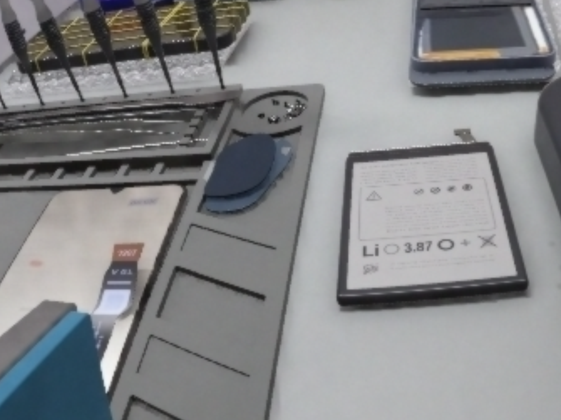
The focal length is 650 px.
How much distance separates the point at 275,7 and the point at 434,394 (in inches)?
13.97

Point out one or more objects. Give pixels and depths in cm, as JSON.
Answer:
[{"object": "open phone", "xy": [464, 37], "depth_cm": 34.1}, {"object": "phone battery", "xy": [436, 206], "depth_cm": 24.3}]

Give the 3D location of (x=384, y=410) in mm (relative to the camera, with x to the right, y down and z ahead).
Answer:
(29, 59, 182)

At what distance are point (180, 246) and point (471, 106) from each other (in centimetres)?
15.8

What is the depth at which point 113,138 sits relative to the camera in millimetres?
336

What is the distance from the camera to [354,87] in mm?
343

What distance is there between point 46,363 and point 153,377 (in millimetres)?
128

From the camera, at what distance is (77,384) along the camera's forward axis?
0.09 m

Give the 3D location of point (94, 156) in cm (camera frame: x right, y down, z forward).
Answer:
(-9.3, -2.5, 31.5)

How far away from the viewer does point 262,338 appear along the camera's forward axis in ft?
0.68

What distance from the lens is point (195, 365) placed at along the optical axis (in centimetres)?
20.6

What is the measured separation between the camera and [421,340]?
20.0 cm

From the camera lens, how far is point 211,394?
0.20m

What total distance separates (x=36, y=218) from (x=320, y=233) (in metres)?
0.14

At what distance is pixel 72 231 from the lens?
0.28 metres
